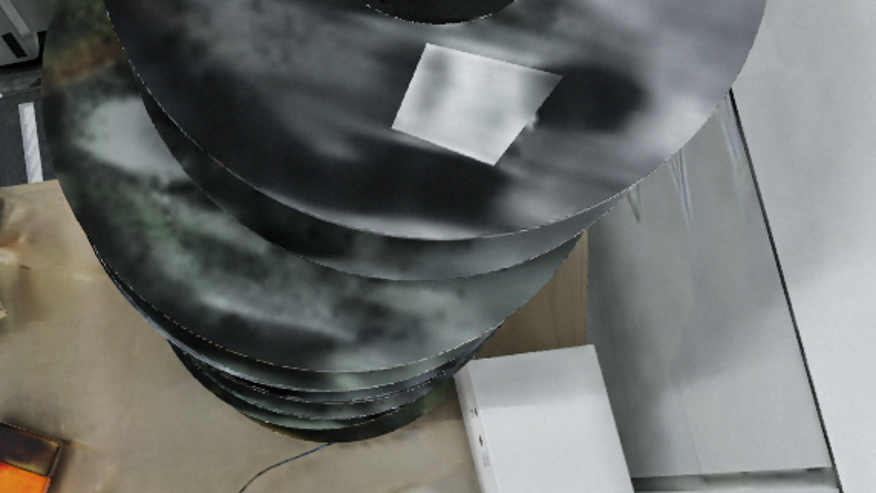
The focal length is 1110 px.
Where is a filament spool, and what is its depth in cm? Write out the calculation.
Location: (610, 54)
Edge pixels: (116, 35), (756, 35)
Size in the image = 756 - 116 = 640 px
Real size ≈ 18.1 cm
Distance from the camera = focal length · real size / size in the image = 1110 · 18.1 / 640 = 31.4 cm
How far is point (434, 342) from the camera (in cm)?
36.1
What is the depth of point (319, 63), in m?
0.309
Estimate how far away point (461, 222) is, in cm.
29.9
